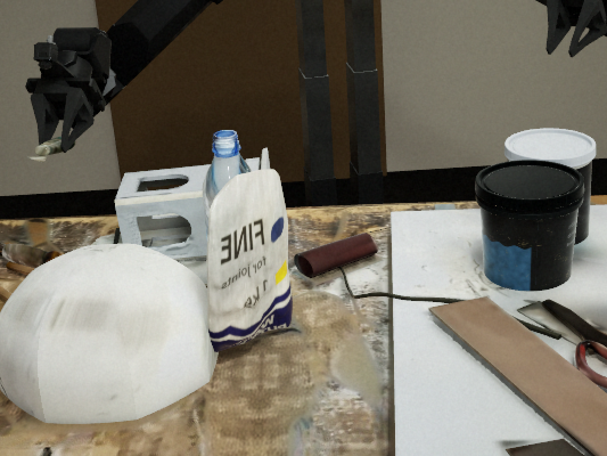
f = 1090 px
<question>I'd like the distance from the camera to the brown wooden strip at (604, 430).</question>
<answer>About 1.01 meters.</answer>
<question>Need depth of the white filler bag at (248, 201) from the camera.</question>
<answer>Maybe 1.19 meters.</answer>
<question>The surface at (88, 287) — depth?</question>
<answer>Roughly 1.16 meters.</answer>
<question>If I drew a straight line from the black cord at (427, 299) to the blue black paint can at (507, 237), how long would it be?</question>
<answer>The distance is about 0.12 meters.</answer>
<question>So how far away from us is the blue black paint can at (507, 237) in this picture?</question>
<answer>That's 1.26 meters.</answer>
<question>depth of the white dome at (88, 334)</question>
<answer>1.13 meters or so.</answer>
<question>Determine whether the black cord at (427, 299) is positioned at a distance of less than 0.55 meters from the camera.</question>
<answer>No</answer>
